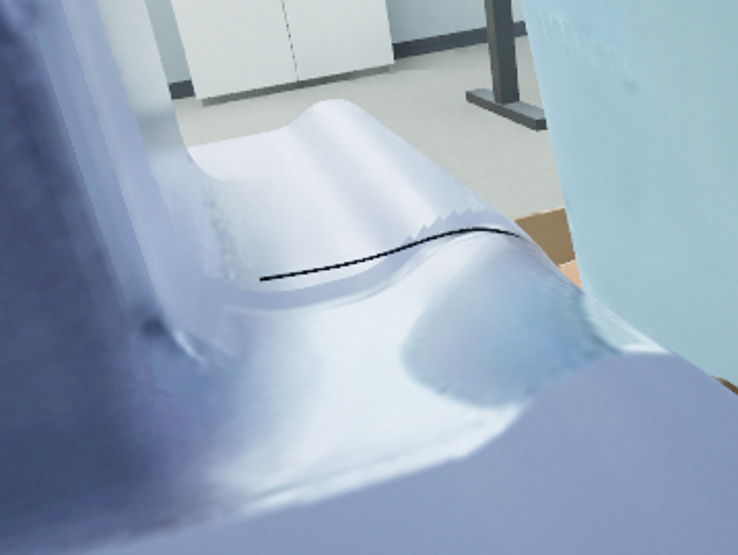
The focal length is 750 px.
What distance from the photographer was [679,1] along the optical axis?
159 millimetres

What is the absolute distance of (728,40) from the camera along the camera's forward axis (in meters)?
0.16

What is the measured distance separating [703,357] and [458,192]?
0.551ft

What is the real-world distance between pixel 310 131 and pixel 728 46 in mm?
501

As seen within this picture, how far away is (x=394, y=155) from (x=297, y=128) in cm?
22.2

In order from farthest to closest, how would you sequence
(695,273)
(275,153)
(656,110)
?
(275,153) > (695,273) > (656,110)

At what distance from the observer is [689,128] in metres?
0.18

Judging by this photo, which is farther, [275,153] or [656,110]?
[275,153]

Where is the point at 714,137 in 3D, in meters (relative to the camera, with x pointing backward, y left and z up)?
(-0.180, -0.086, 0.035)

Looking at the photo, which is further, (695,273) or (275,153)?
(275,153)

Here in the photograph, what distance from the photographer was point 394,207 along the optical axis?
0.40 meters

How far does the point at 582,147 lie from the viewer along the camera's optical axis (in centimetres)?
22.4

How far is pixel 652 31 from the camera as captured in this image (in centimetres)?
17.0

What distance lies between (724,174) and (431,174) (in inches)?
9.70

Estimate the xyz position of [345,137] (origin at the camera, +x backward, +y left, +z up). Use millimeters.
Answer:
(-557, 16, 104)

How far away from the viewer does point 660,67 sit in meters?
0.18

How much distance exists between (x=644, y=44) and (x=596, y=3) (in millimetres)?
15

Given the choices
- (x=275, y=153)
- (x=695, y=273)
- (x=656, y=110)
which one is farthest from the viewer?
(x=275, y=153)

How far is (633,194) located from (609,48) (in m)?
0.05

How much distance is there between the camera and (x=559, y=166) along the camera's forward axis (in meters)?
0.25

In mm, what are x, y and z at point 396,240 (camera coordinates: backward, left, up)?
(-366, -14, 18)

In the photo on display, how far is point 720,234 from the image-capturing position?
20.4 cm

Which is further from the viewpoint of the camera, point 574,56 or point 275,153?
point 275,153
